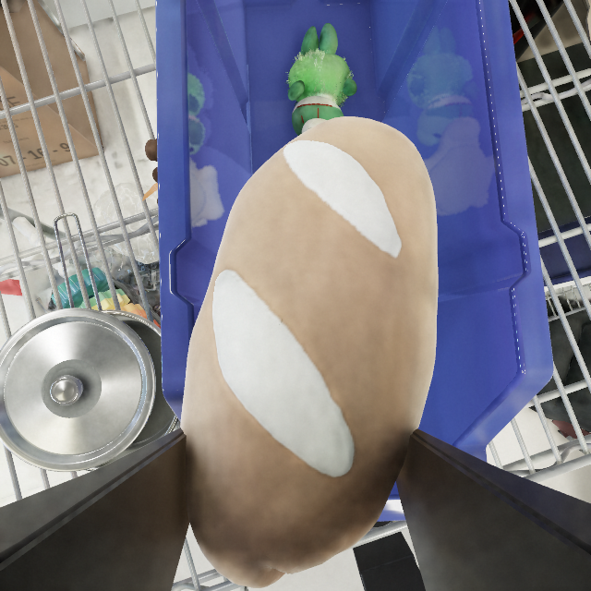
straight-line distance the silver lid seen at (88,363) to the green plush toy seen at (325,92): 23 cm
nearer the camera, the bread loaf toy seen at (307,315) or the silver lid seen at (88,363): The bread loaf toy
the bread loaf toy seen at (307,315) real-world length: 12 cm
